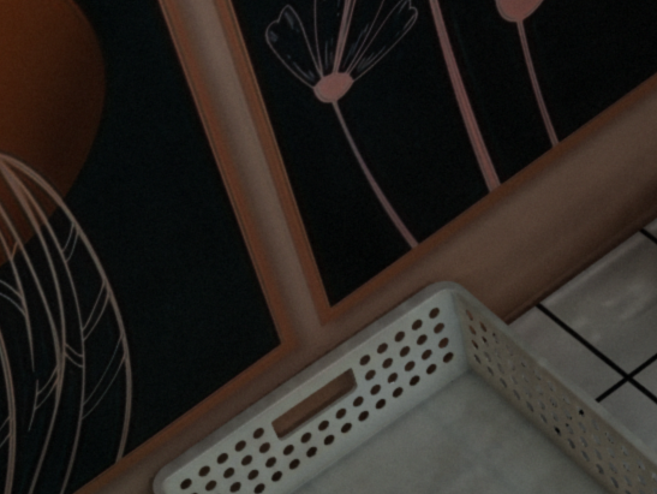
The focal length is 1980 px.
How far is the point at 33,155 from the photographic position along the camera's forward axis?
3.625 feet

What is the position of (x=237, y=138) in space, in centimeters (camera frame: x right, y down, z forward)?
(-5.5, -6.5, 119.4)

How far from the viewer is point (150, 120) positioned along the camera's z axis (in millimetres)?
1145

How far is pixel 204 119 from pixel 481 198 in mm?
266

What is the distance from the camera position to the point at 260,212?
1.238 m

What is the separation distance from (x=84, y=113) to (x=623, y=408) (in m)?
0.455

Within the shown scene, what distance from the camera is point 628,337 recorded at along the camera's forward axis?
139.7 centimetres

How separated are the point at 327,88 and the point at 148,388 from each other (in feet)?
0.727

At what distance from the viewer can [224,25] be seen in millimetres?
1143

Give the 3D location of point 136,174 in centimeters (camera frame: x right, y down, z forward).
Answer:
(-11.2, -4.2, 115.9)

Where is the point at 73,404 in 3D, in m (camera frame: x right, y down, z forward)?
(-0.157, 0.097, 1.223)

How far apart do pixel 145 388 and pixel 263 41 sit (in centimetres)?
24.0

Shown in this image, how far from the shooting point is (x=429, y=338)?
1.367 m

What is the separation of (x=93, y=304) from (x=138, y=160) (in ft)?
0.318

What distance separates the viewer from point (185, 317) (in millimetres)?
1245

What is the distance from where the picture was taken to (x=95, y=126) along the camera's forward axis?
112.2cm

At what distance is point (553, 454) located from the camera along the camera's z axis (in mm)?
1336
